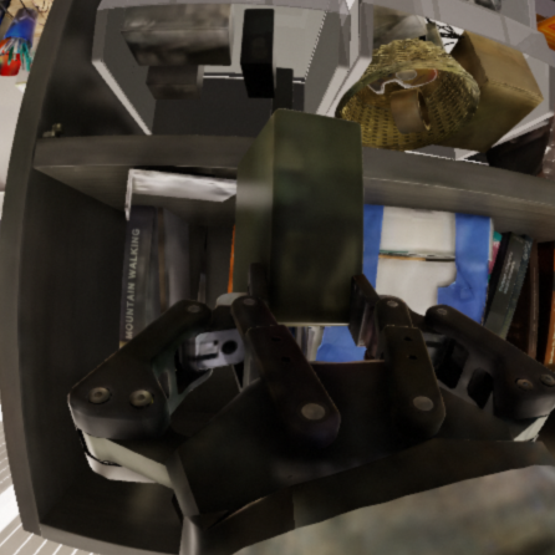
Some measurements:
> how far left right up down to get on the light grey bin at [493, 25]
Report lengths in inches.
right: 10.5, then up: 8.7
> How far forward of the tool tip is the light grey bin at [493, 25], along the tool axis, in inches? Number only.
9.0
